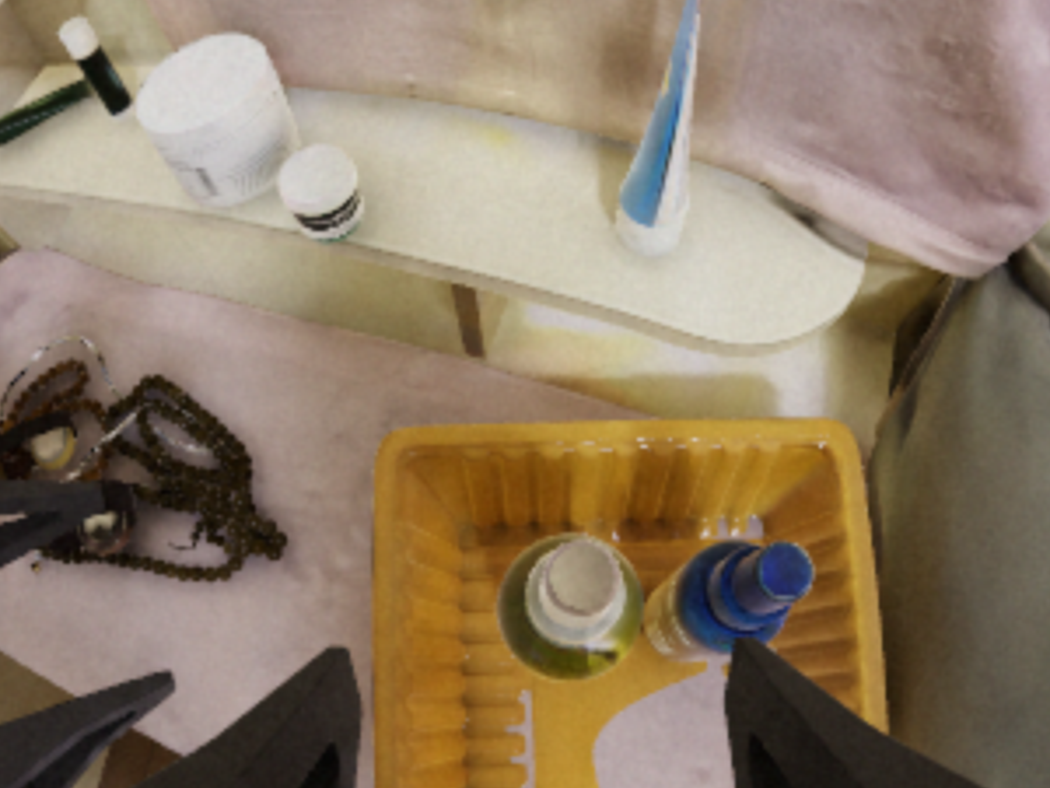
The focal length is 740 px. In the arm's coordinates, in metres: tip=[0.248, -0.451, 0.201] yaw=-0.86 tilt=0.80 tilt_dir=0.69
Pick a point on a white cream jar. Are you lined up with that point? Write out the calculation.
White cream jar: pixel (253, 152)
Going straight down, the gripper lands at: (539, 689)
Offset right in the picture: about -0.115 m
Offset up in the picture: about 0.214 m
Picture right, in the arm's axes = (cos(yaw), sin(yaw)) = (cos(-0.86), sin(-0.86)) = (0.652, -0.758)
Picture up, in the arm's axes = (-sin(yaw), cos(yaw)) = (0.758, 0.652)
Move = offset right * picture right + offset up * picture up = -0.115 * (0.652, -0.758) + 0.214 * (0.758, 0.652) = (0.087, 0.227) m
Target = tip + move = (0.248, -0.451) + (0.087, 0.227) = (0.335, -0.224) m
Distance to move = sqrt(0.087^2 + 0.227^2) = 0.243 m
Lined up (within 0.02 m)? 0.243 >= 0.02, so no
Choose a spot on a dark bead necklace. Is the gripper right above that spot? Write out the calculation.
Dark bead necklace: pixel (222, 520)
Going straight down, the gripper lands at: (539, 689)
Offset right in the picture: about -0.157 m
Offset up in the picture: about 0.083 m
Picture right, in the arm's axes = (cos(yaw), sin(yaw)) = (cos(-0.86), sin(-0.86)) = (0.652, -0.758)
Picture up, in the arm's axes = (-sin(yaw), cos(yaw)) = (0.758, 0.652)
Move = offset right * picture right + offset up * picture up = -0.157 * (0.652, -0.758) + 0.083 * (0.758, 0.652) = (-0.039, 0.173) m
Target = tip + move = (0.248, -0.451) + (-0.039, 0.173) = (0.209, -0.278) m
Distance to move = sqrt((-0.039)^2 + 0.173^2) = 0.177 m
Lined up (within 0.02 m)? 0.177 >= 0.02, so no
